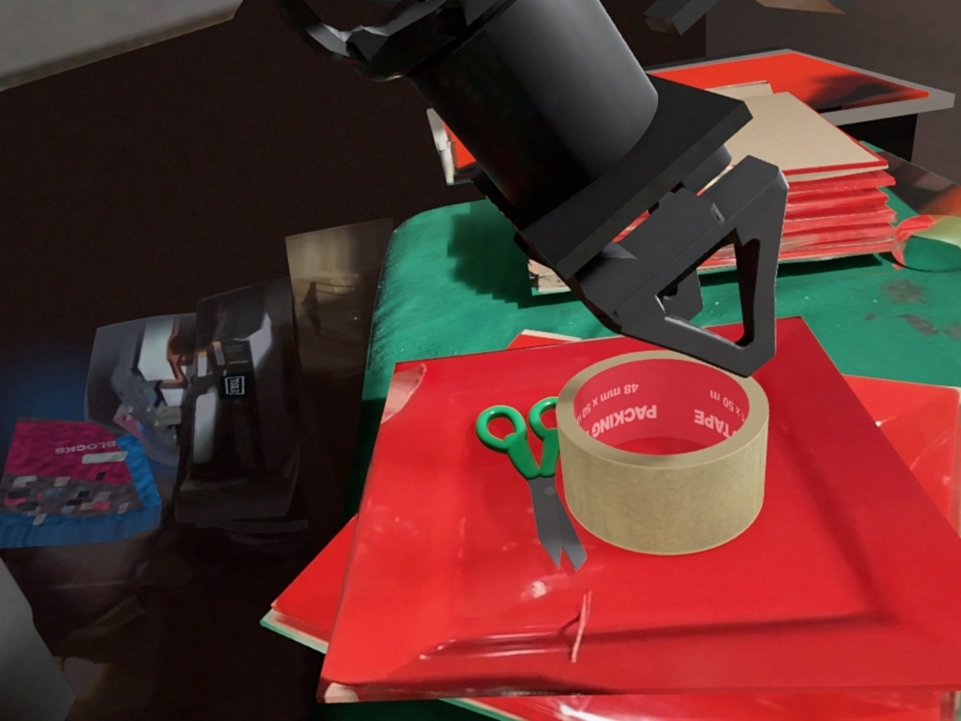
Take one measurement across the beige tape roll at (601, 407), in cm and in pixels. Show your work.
Real span ≈ 8.5 cm
Opposite edges: (560, 452), (765, 452)
Apparent span = 765 − 560 = 205 px
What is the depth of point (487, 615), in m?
0.309
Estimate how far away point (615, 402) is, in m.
0.380
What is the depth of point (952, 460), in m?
0.348
